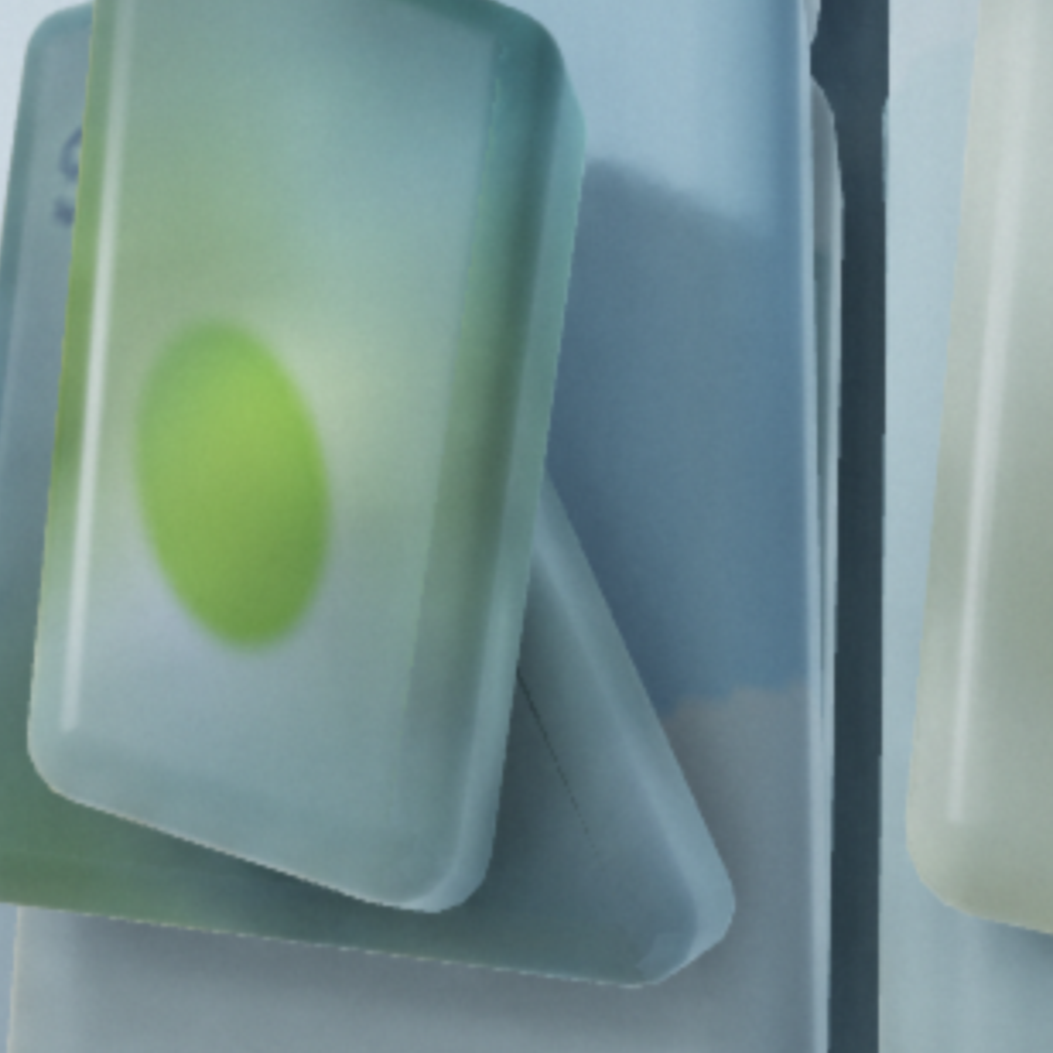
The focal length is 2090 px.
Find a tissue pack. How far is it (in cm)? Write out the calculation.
Pixel: (432, 135)
Endpoints: (62, 358), (550, 423)
Span in the image = √((550 - 62)² + (423 - 358)²) = 492 px
Actual span ≈ 4.7 cm
Distance = focal length · actual span / span in the image = 2090 · 4.7 / 492 = 20.0 cm
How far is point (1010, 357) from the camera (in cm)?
15.4
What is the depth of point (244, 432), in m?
0.193
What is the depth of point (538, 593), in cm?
21.2
